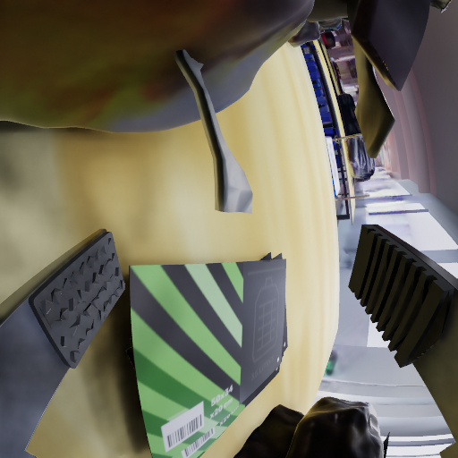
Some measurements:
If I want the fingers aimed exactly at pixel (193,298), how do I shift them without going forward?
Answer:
2.5 centimeters to the left; 4.9 centimeters down
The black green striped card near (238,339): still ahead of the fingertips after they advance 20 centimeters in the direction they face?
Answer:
no
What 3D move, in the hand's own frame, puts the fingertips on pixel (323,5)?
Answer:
3.9 centimeters to the right; 10.8 centimeters up; 3.3 centimeters forward
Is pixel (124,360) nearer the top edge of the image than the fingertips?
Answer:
no
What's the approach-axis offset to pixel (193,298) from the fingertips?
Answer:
4.2 centimeters
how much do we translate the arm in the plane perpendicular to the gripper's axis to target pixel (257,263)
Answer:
1.9 centimeters to the right; 6.3 centimeters down
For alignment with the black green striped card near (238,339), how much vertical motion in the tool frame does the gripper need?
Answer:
10.6 centimeters down
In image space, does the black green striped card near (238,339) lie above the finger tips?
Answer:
no
